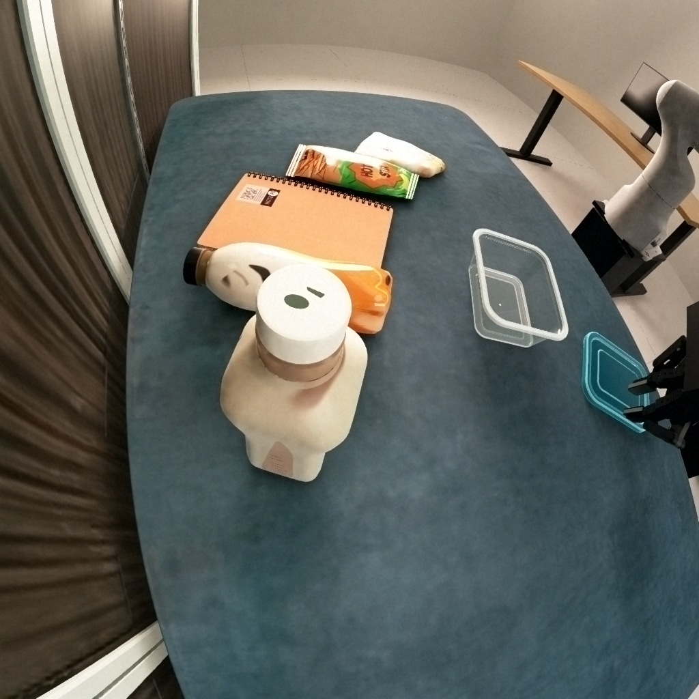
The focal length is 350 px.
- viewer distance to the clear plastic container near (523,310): 42 centimeters
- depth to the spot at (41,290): 21 centimeters
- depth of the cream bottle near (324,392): 13 centimeters
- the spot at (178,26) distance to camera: 48 centimeters
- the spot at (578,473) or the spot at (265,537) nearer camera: the spot at (265,537)
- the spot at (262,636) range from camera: 21 centimeters
